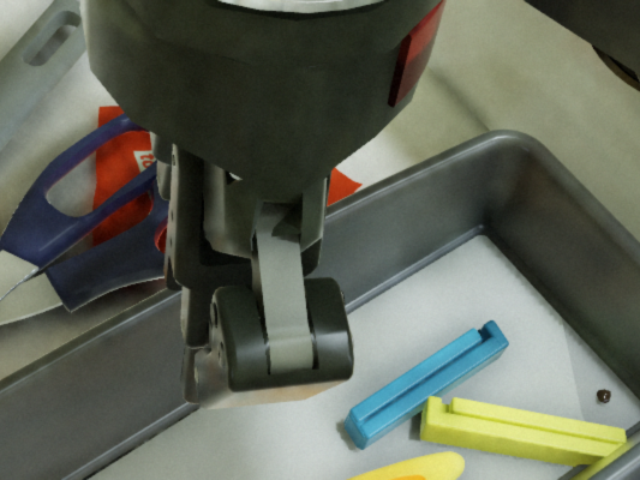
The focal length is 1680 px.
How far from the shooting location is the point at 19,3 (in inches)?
24.02

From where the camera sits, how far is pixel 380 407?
513mm

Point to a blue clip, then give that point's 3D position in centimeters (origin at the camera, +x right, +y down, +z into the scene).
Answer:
(411, 391), at (2.8, 4.7, 51.7)

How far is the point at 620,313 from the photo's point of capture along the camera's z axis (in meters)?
0.53

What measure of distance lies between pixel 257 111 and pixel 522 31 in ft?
0.82

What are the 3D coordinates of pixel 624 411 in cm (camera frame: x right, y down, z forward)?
(9.7, 5.4, 53.2)

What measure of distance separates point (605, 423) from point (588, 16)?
0.24 m

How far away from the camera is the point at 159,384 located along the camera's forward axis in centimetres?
50.6

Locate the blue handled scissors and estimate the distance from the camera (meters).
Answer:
(137,262), 0.539 meters

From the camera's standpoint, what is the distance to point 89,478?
19.86 inches

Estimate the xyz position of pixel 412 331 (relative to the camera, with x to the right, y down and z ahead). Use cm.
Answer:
(3.0, 3.0, 54.1)

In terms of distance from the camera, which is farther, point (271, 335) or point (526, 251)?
point (526, 251)

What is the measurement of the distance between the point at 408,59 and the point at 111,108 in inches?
10.83

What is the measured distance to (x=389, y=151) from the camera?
23.26 inches

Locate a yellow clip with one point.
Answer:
(581,439)

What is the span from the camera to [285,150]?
332 mm

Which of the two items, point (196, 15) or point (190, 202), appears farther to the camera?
point (190, 202)

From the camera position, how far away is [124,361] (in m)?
0.49

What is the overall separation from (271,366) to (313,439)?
172mm

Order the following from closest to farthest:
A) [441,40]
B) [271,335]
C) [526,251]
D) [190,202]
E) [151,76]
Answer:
[151,76] → [271,335] → [190,202] → [526,251] → [441,40]
